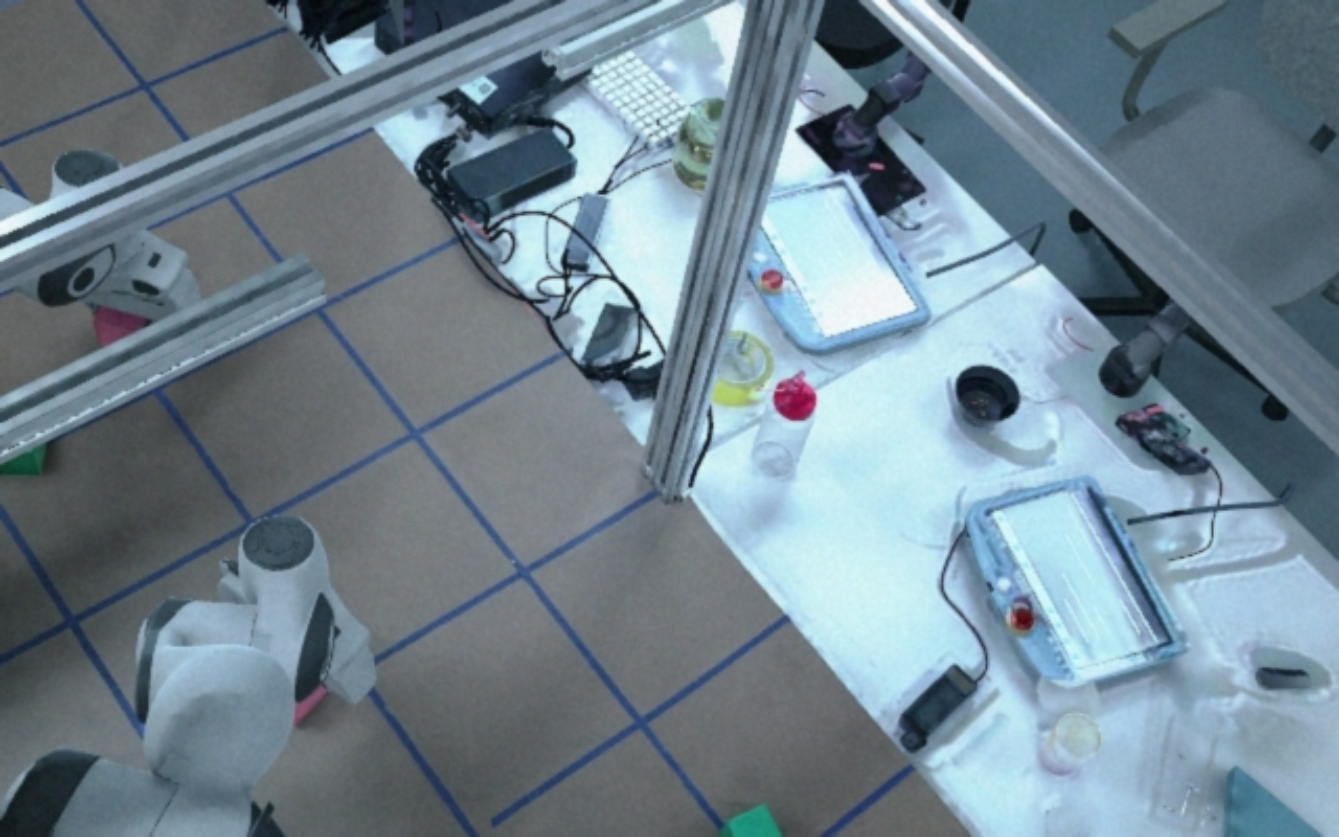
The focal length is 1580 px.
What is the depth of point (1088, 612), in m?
2.111
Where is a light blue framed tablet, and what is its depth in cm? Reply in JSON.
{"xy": [812, 233], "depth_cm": 240.5}
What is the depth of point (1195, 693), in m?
2.112
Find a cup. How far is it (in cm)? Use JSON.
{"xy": [1080, 733], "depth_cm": 197.9}
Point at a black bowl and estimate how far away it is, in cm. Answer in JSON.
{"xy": [1001, 383], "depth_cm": 231.4}
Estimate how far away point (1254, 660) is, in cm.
215.2
